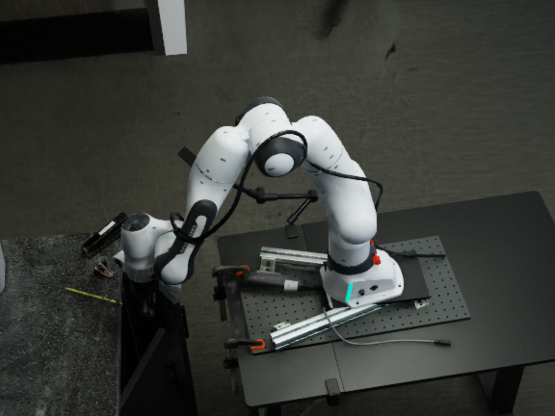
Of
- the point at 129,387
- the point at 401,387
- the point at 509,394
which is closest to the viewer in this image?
the point at 129,387

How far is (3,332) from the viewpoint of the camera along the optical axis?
270.6cm

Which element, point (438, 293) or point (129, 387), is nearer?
point (129, 387)

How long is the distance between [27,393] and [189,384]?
0.671m

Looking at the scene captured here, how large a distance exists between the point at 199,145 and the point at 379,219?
162.5 cm

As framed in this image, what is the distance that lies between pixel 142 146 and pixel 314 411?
1.575 metres

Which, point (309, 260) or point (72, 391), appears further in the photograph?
point (309, 260)

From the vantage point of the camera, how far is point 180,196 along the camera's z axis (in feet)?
13.910

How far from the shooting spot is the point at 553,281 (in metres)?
2.823

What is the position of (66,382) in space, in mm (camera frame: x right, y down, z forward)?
(-556, 462, 2590)

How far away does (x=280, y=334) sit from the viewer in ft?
8.730

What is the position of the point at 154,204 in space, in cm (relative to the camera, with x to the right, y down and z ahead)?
(-52.6, -1.4, 421.3)

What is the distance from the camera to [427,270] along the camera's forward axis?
2849 millimetres

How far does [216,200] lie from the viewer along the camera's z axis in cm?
233.1

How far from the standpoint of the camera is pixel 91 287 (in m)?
2.808

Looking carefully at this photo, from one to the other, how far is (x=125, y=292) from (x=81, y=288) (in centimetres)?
32.8

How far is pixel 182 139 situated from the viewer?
176.73 inches
